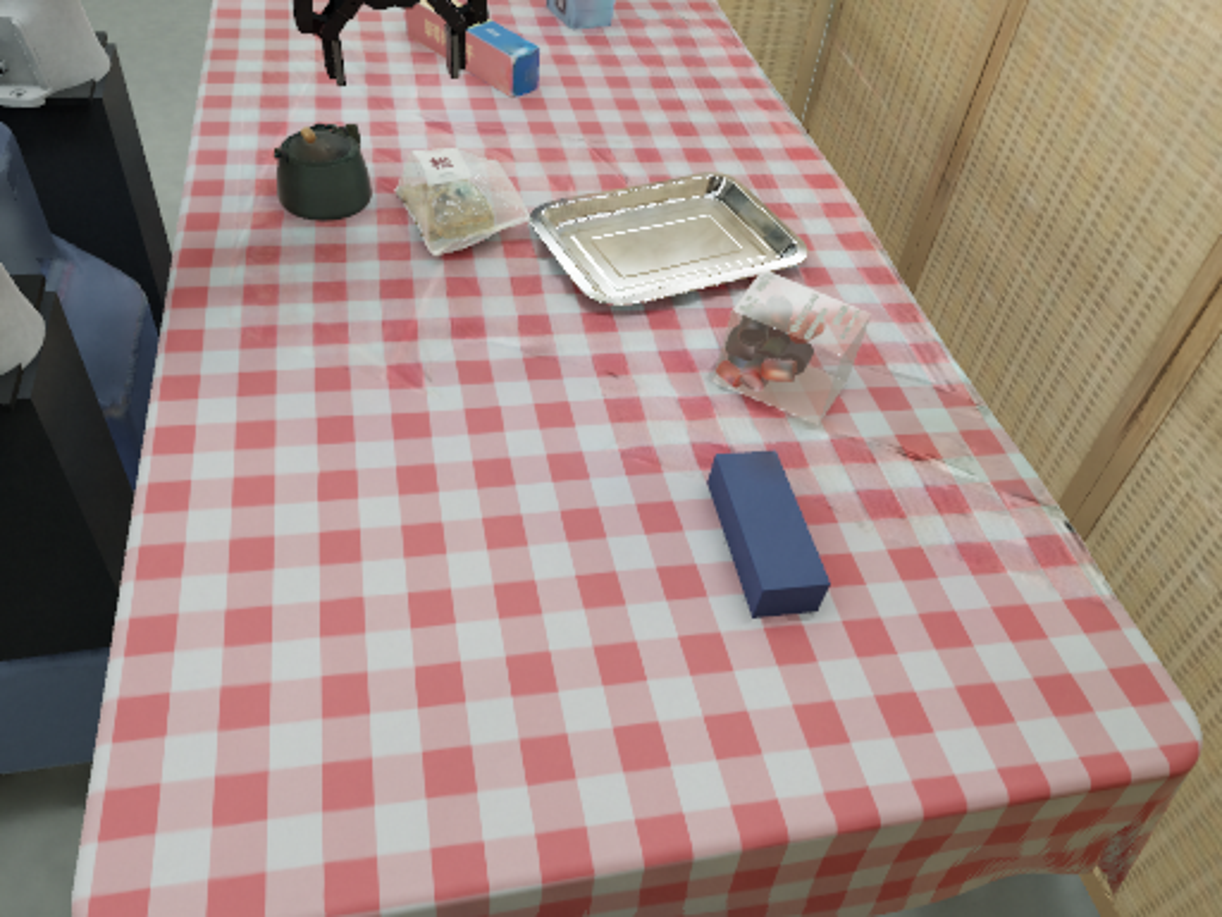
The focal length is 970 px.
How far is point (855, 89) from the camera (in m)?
1.693
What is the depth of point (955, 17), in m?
1.391
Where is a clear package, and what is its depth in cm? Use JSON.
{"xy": [793, 349], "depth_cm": 80.2}
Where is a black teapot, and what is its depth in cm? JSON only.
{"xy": [342, 182], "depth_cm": 95.6}
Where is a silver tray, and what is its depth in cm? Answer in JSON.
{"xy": [681, 239], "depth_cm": 101.2}
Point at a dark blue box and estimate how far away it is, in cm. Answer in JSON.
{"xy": [762, 536], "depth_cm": 69.9}
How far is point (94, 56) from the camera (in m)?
1.114
